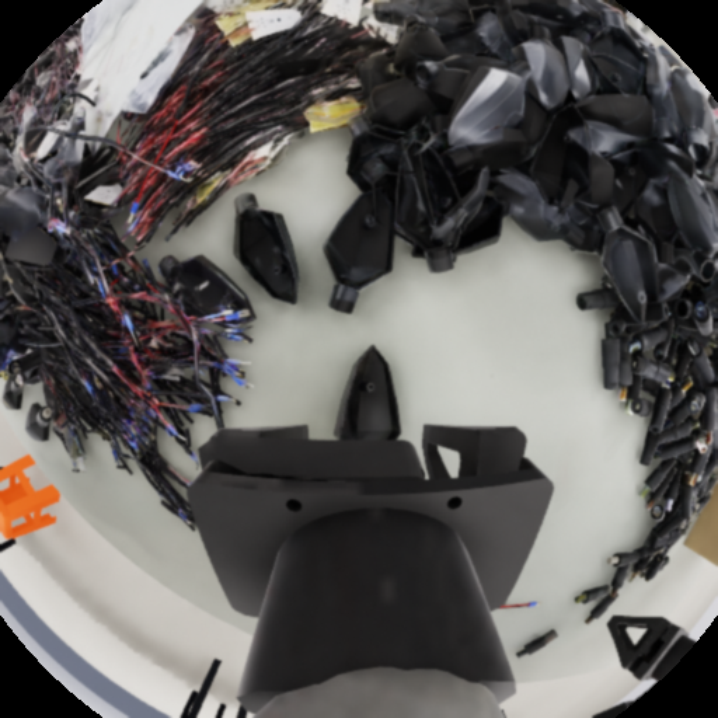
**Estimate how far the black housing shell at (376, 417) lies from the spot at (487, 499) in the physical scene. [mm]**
~143mm.

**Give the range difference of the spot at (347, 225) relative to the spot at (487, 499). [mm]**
~126mm.

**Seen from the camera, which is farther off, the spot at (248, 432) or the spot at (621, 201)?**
The spot at (621, 201).

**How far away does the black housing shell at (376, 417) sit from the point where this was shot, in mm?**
~209mm.

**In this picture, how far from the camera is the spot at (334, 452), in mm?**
~89mm.

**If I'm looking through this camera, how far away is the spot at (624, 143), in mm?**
~126mm.

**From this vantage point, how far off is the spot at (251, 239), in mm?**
~204mm.

